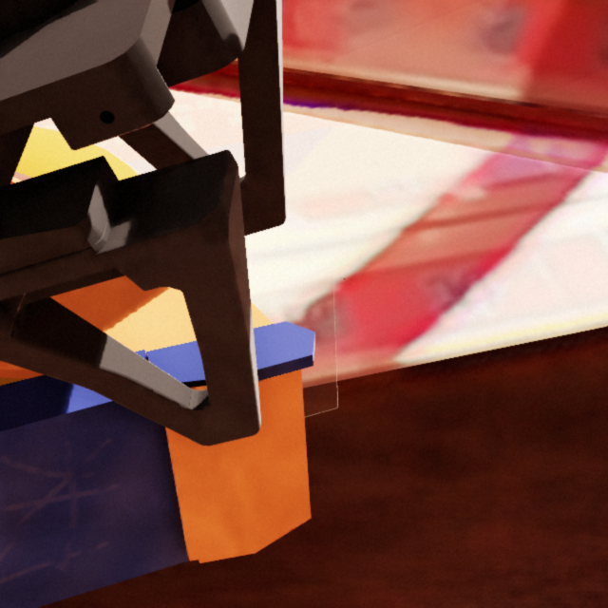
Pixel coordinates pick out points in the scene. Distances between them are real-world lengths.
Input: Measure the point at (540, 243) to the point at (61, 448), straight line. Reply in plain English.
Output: The actual distance between the point at (540, 243) and the point at (61, 448) is close to 193 millimeters.
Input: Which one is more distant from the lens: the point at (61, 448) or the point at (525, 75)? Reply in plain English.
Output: Between the point at (61, 448) and the point at (525, 75), the one lying at greater depth is the point at (525, 75).
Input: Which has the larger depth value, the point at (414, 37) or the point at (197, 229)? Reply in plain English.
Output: Seen from the camera, of the point at (414, 37) and the point at (197, 229) the further one is the point at (414, 37).
